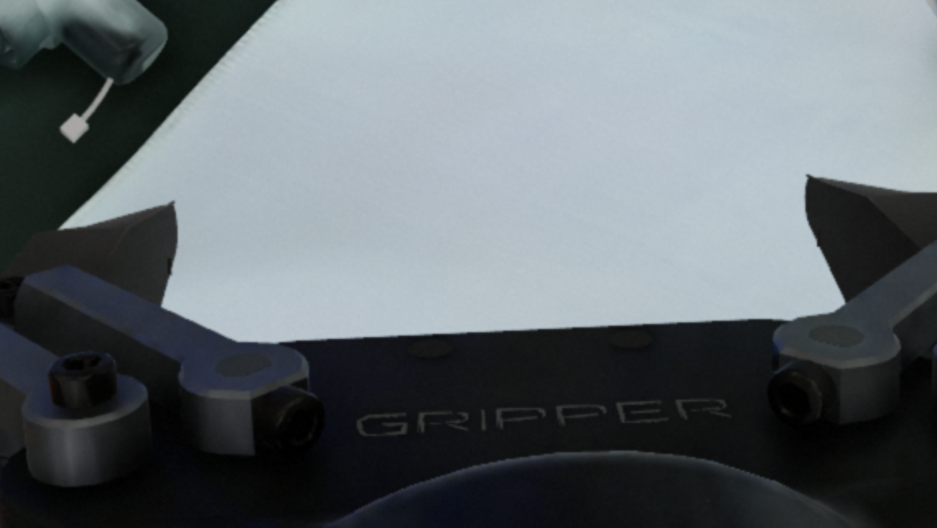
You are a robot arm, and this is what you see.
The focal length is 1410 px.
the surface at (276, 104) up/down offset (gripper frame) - Down 3.5 centimeters.
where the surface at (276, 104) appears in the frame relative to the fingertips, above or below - Above.
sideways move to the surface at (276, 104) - Left 5.6 centimeters.
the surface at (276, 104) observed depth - 43.5 centimeters.
